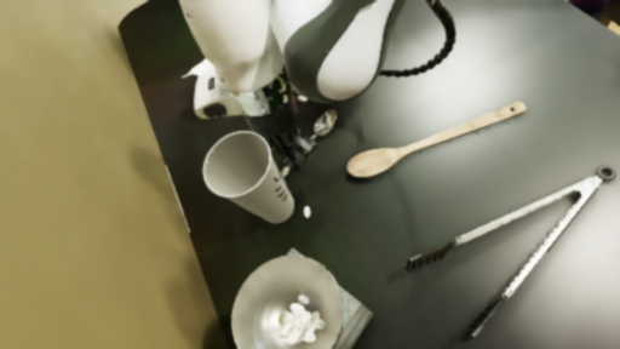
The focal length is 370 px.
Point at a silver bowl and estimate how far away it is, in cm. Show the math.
Location: (283, 276)
Edges: (234, 302), (343, 302)
Size in pixels = 343 − 234 = 109 px
Actual size ≈ 12.0 cm
Depth = focal length × actual size / size in pixels = 370 × 12.0 / 109 = 40.7 cm
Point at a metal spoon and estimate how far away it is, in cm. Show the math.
Location: (327, 116)
Edges: (314, 133), (336, 111)
Size in pixels = √((336 − 314)² + (133 − 111)²) = 31 px
Actual size ≈ 5.6 cm
Depth = focal length × actual size / size in pixels = 370 × 5.6 / 31 = 66.8 cm
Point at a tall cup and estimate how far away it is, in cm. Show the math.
Location: (250, 172)
Edges: (210, 150), (289, 191)
Size in pixels = √((289 − 210)² + (191 − 150)²) = 89 px
Actual size ≈ 13.5 cm
Depth = focal length × actual size / size in pixels = 370 × 13.5 / 89 = 56.1 cm
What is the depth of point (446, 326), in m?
0.504
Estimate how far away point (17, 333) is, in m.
0.269
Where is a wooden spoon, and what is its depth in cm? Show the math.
Location: (378, 165)
Edges: (347, 171), (524, 112)
Size in pixels = √((524 − 347)² + (171 − 112)²) = 187 px
Actual size ≈ 29.7 cm
Depth = focal length × actual size / size in pixels = 370 × 29.7 / 187 = 58.8 cm
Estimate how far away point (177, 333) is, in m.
0.459
